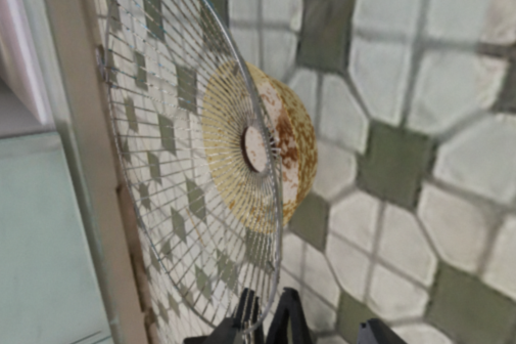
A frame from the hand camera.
how far is the wire fan guard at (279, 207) away from the gripper tips
I need it in centimeters. No need to be exact.

5 centimetres

